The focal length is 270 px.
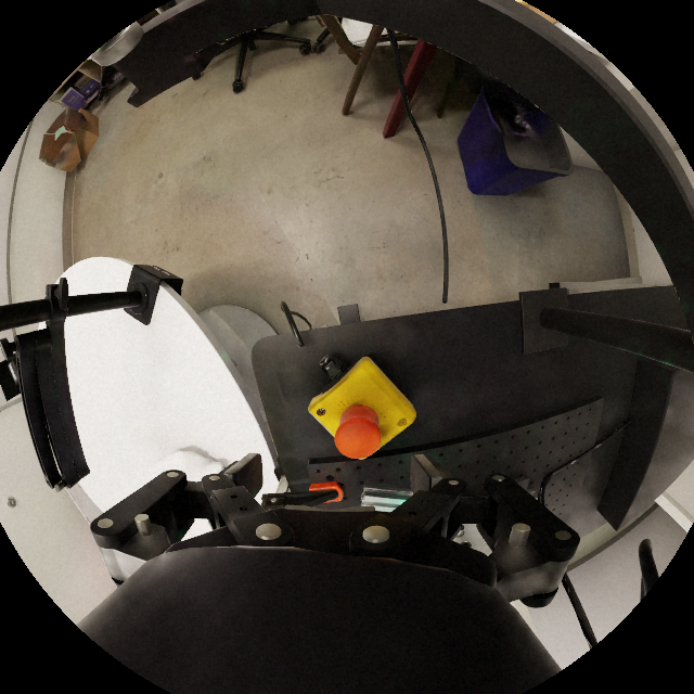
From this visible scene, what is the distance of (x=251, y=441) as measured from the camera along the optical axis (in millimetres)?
403

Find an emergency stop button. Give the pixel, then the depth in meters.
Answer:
[365,416], 0.207 meters

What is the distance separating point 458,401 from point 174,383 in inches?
17.25

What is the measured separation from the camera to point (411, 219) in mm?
961

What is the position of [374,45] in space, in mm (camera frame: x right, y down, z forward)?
(87, -949, 446)

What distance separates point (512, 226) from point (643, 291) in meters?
0.838

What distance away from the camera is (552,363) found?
0.280 metres

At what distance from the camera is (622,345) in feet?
0.452

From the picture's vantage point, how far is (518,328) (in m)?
0.273

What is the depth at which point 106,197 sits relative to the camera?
0.967 metres

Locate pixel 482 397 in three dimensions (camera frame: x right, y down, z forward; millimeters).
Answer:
(163, 61, 292)

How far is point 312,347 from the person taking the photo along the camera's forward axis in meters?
0.288

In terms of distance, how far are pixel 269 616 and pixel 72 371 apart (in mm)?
780

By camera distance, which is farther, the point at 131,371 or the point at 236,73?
the point at 236,73

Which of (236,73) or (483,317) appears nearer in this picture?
(483,317)

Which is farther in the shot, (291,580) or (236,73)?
(236,73)

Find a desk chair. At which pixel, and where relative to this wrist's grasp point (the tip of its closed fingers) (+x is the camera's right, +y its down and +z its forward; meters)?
(307,49), offset (-0.194, -1.575, 0.581)

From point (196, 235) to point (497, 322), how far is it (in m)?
1.226

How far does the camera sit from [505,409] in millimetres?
294
